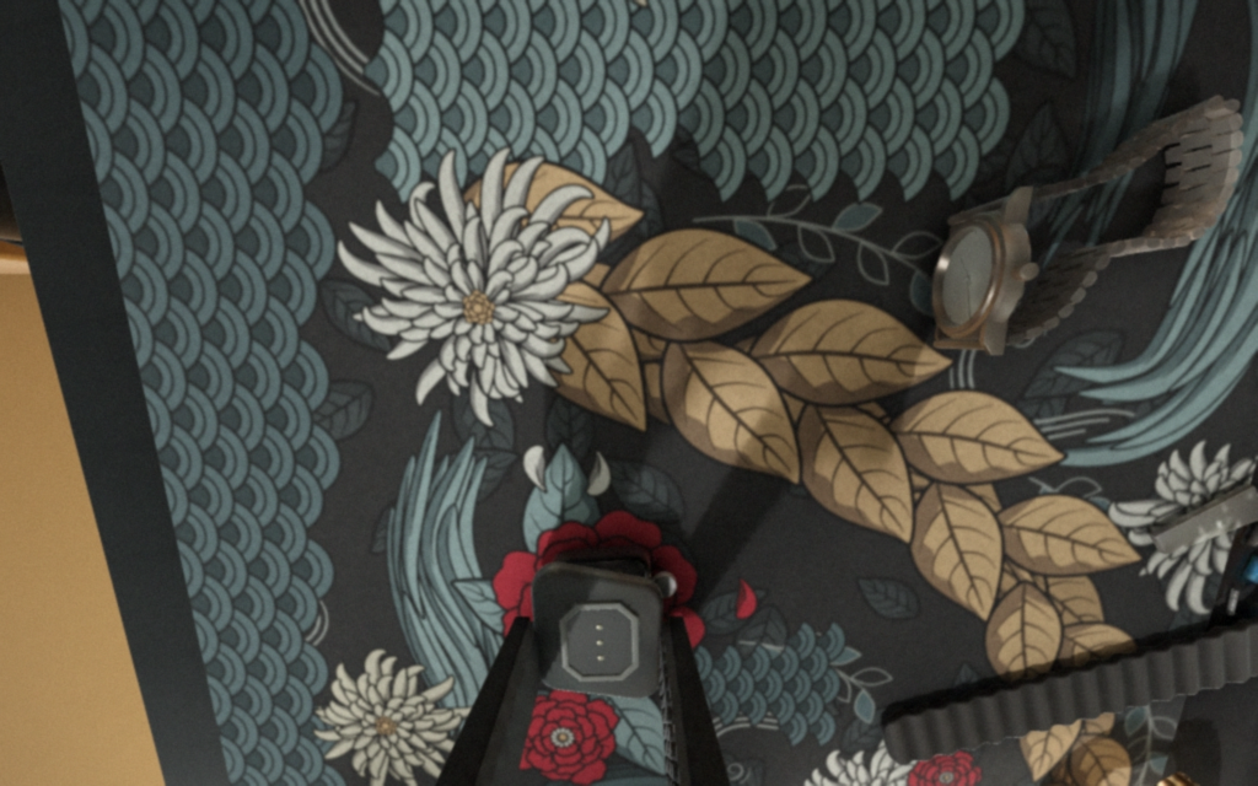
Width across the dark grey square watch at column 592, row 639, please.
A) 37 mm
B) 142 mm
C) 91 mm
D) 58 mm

A

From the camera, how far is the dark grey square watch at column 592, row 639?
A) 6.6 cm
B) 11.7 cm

B

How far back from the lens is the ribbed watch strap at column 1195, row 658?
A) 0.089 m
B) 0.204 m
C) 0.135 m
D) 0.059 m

C

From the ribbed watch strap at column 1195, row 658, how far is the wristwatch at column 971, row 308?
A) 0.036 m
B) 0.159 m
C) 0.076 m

B

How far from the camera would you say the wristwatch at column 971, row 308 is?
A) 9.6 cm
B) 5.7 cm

A

